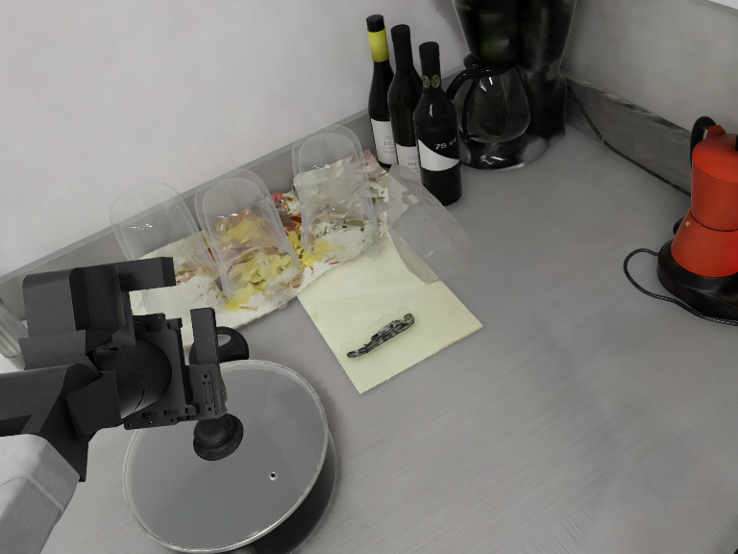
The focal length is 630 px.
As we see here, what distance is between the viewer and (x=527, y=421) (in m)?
0.824

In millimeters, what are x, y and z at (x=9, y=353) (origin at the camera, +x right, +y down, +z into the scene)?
(-542, 115, 949)

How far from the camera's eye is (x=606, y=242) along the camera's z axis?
1.021 metres

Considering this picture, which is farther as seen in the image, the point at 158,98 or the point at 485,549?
the point at 158,98

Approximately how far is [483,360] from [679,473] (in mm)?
280

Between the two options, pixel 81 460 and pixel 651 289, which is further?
pixel 651 289

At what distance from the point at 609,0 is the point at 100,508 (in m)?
1.094

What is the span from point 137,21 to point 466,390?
28.31 inches

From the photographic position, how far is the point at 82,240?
1082mm

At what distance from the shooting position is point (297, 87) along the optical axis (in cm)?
113.1

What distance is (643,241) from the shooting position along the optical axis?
101.0 centimetres

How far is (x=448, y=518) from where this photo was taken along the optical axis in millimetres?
752

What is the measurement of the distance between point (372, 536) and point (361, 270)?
44.5cm

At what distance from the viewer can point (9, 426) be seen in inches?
14.72

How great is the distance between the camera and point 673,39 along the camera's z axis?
974 mm

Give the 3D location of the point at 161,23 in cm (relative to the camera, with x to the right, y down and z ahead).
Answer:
(-31.3, -38.3, 95.3)

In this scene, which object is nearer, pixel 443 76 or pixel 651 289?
pixel 651 289
